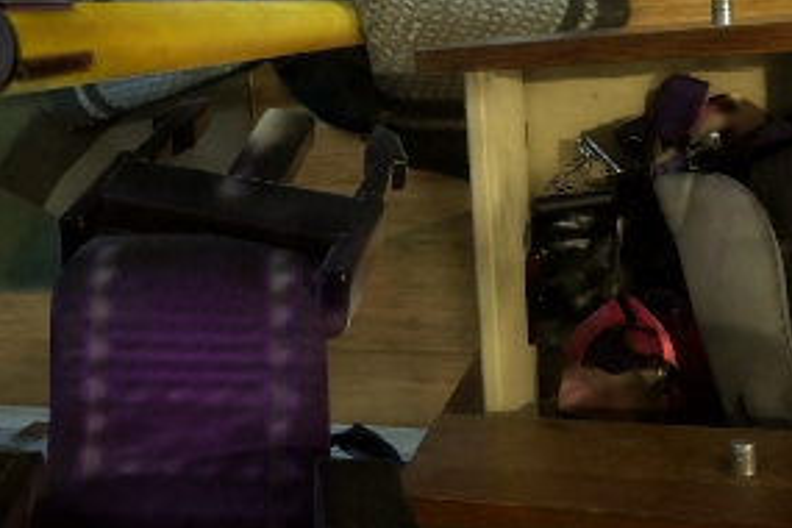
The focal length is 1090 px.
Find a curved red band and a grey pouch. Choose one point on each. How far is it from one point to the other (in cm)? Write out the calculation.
Curved red band: at (618, 359), depth ≈ 74.9 cm
Grey pouch: at (726, 304), depth ≈ 70.7 cm
Offset in the image plane ≈ 7.1 cm
Depth offset = 74.9 - 70.7 = 4.2 cm
Distance = sqrt(offset in the image plane^2 + depth offset^2) = sqrt(7.1^2 + 4.2^2) = 8.2 cm
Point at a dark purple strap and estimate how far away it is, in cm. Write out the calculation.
Pixel: (673, 95)
Opposite edges: (658, 135), (692, 77)
Apparent span = sqrt((692 - 658)^2 + (135 - 77)^2) = 67 px
Actual span ≈ 4.9 cm
Distance = focal length * actual span / apparent span = 1090 * 4.9 / 67 = 79.7 cm
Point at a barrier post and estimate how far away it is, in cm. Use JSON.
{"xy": [93, 45], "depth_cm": 79.4}
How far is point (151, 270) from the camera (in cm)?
10.4
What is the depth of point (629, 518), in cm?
53.1
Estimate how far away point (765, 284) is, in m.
0.697
